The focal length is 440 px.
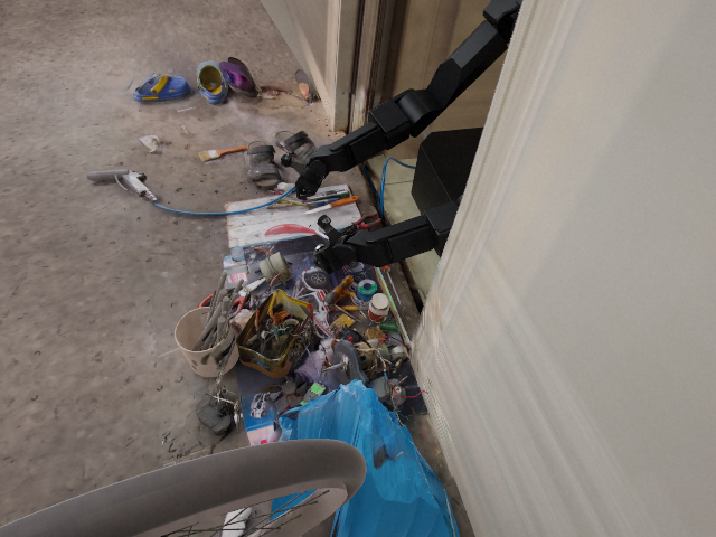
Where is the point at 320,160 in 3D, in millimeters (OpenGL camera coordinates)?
(-106, 304, -1253)

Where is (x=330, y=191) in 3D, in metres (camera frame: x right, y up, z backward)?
(-0.088, 0.247, -1.433)

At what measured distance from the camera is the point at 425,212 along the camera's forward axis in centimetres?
105.1

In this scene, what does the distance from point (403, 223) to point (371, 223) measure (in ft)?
1.041

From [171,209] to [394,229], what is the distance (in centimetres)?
73.3

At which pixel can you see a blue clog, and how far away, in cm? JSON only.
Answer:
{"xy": [167, 84], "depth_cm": 172.8}

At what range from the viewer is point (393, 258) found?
1059 millimetres

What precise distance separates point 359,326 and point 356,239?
0.743 ft

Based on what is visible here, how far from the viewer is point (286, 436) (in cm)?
88.7

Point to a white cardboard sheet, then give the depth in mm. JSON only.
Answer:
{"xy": [292, 218], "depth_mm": 1375}

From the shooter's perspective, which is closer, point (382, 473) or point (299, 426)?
point (382, 473)

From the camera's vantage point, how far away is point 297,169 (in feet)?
4.356

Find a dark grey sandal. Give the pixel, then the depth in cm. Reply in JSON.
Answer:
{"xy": [272, 177], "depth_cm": 147.0}

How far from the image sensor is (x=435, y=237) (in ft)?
3.342

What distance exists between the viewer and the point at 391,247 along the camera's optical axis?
1.035m

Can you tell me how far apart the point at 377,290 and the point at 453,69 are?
633 millimetres

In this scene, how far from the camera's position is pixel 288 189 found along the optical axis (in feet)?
4.720

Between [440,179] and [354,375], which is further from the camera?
[440,179]

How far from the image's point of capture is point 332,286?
1214 millimetres

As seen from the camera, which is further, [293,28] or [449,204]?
[293,28]
